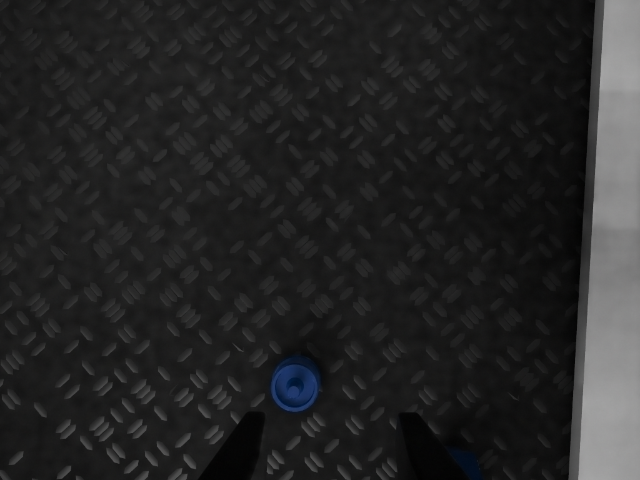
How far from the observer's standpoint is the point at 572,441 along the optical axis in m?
0.170

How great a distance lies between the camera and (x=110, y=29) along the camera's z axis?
18.2 cm

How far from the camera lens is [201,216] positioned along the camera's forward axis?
0.177m

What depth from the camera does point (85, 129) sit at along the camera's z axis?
0.587 ft

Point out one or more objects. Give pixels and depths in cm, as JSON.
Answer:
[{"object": "small blue stepped cylinder", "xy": [301, 376], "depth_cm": 16.0}]

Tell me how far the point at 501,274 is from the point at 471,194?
2.7cm

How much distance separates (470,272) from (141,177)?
0.108 m

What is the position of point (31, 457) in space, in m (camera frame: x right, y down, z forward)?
(-0.087, 0.066, 0.170)

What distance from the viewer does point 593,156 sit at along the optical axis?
0.175 m

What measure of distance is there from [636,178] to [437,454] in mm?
118

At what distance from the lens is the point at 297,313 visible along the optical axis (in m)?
0.175

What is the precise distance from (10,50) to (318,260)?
0.120m

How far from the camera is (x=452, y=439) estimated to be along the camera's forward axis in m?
0.172

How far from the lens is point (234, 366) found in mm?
173

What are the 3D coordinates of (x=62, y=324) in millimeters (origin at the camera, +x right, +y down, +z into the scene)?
(-79, 26, 173)
